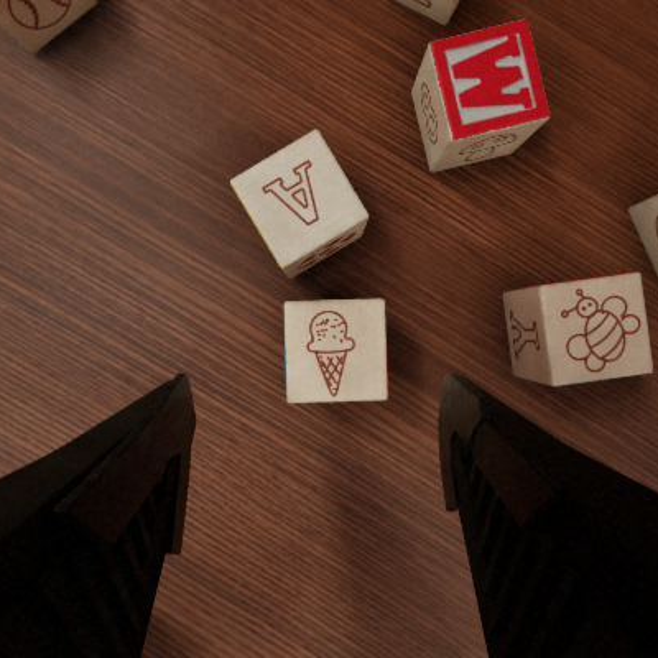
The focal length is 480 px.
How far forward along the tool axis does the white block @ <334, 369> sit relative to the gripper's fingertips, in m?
Approximately 0.03 m.

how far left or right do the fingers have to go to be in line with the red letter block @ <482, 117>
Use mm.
Best guess: 48 mm to the right.

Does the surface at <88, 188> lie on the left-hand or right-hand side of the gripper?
From what I can see, left.

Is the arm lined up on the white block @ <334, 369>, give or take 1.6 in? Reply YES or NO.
YES.

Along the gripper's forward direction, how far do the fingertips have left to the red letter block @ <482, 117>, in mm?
75 mm.

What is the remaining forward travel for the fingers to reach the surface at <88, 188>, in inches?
It's 4 in.

